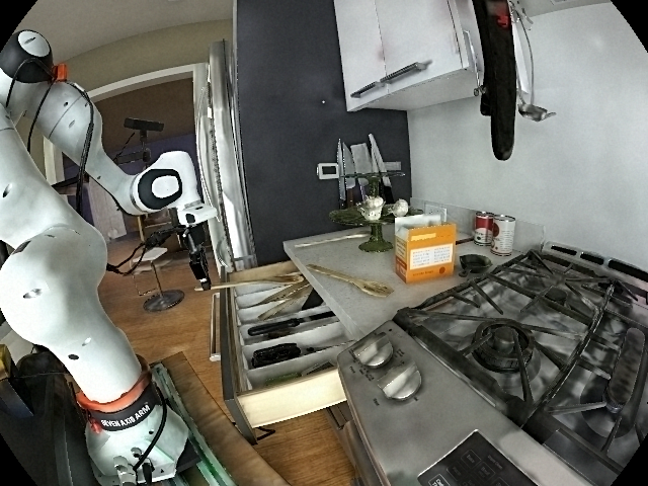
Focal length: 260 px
Where along the depth axis is the point at (153, 389), counting from the camera, in cm? Answer: 29.3
Where along the depth axis is the wooden spoon at (284, 280), counting from the camera, in cm? Answer: 69.8
Where along the depth axis is the cabinet door at (421, 33), counting from the camera, in cm? Answer: 48.8
Where along the depth axis is the black handled utensil at (263, 328), counting from the camera, in cm? Answer: 61.8
Where along the depth axis is the point at (144, 329), counting from the camera, in cm? Answer: 190.4
Where along the depth axis is the utensil drawer at (252, 408), counting from the camera, in cm? Answer: 39.8
